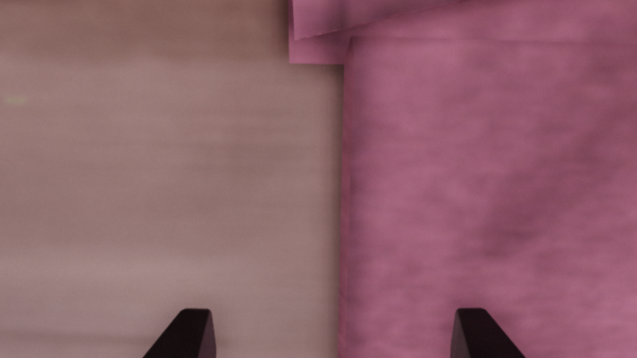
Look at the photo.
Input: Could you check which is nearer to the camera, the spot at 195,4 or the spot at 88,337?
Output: The spot at 195,4.
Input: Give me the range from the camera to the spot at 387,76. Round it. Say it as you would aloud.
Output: Four inches.
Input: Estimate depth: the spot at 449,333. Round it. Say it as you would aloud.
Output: Five inches.
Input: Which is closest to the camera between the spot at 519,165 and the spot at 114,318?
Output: The spot at 519,165.
